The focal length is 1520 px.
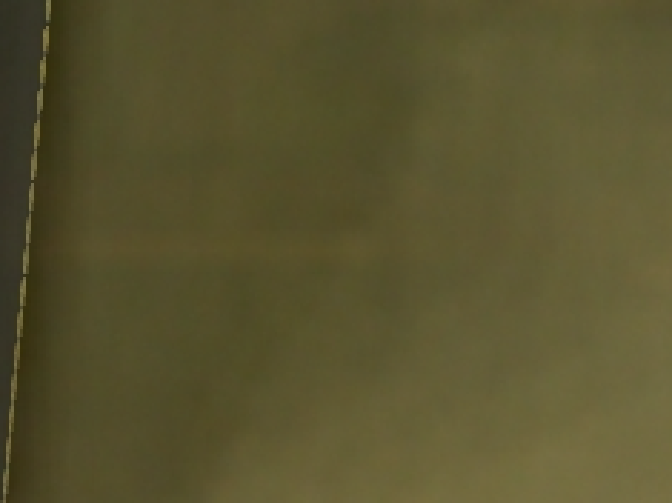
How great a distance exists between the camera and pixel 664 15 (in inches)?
4.13

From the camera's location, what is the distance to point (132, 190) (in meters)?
0.10

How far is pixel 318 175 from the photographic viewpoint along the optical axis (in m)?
0.10

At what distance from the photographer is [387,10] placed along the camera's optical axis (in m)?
0.10

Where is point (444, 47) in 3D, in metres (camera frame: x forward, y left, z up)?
(0.104, -0.007, 0.014)

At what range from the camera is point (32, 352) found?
0.10m

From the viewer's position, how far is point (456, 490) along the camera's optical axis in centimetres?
10.8

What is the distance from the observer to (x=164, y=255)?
0.343ft

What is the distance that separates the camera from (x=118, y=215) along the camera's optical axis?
104 millimetres

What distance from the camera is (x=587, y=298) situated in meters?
0.11
